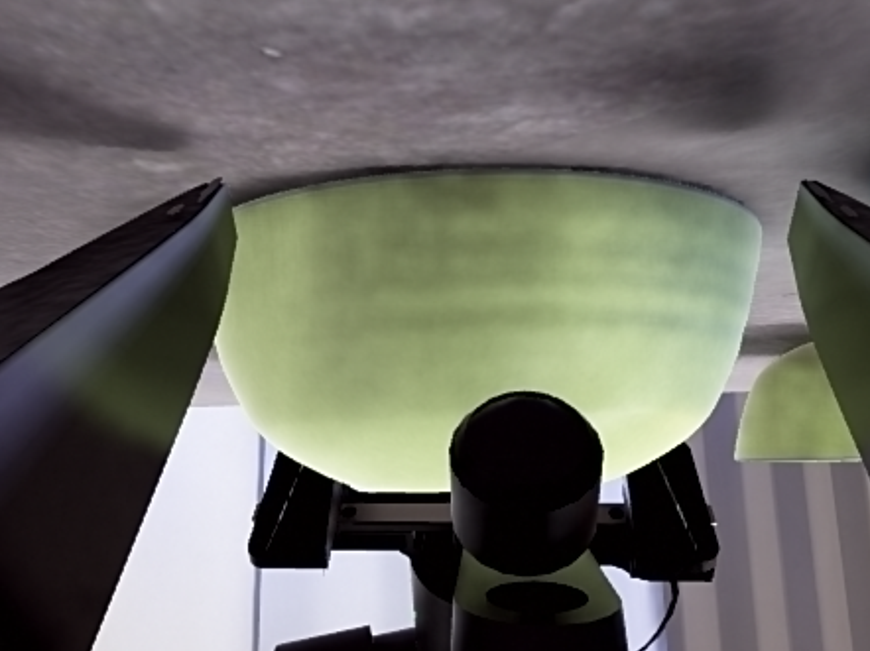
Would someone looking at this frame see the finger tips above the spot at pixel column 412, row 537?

yes

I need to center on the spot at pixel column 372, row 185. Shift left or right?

left

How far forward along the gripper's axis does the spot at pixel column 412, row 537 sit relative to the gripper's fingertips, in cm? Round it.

approx. 9 cm

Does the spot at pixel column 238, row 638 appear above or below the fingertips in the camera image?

below

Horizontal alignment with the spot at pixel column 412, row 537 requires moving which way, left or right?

left

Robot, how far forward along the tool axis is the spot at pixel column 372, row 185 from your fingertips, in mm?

approx. 12 mm

